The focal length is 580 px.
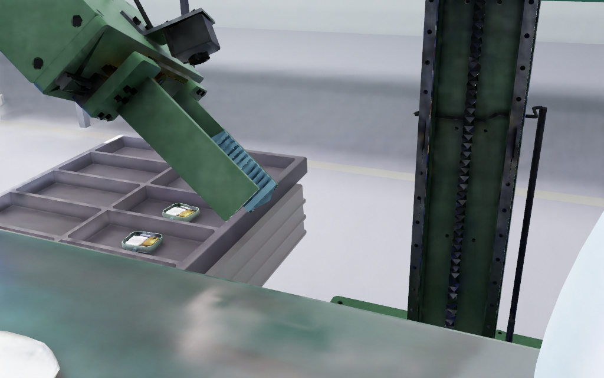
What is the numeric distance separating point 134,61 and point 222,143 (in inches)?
3.67

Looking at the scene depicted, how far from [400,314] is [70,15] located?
3.247 ft

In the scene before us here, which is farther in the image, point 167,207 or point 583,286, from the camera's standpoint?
point 167,207

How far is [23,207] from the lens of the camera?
36.50 inches

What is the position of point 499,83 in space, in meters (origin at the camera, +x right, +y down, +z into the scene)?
(0.267, -0.142, 0.788)

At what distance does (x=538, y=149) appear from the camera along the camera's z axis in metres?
0.844

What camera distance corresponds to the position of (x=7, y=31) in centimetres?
25.7

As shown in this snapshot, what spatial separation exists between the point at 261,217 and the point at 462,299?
1.156 ft

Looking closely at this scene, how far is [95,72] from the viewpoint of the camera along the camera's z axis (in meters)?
0.279

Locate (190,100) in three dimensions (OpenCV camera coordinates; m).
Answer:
(-0.068, -0.055, 0.359)

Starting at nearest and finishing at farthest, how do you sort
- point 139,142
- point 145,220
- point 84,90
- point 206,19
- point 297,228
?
1. point 84,90
2. point 206,19
3. point 145,220
4. point 297,228
5. point 139,142

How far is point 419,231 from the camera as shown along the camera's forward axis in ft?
2.896

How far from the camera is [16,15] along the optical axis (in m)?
0.257

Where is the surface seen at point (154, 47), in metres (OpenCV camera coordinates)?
(-0.081, -0.078, 0.320)

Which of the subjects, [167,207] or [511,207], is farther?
[167,207]

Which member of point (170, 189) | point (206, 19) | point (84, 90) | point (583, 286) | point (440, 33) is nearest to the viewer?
point (583, 286)

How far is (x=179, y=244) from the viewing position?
0.806 metres

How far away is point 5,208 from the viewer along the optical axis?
92.4 centimetres

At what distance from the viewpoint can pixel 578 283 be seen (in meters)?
0.112

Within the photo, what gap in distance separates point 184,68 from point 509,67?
0.547 meters

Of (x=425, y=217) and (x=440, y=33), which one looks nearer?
(x=440, y=33)

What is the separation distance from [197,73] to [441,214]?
58.9 cm

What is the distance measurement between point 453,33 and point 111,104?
0.606 meters
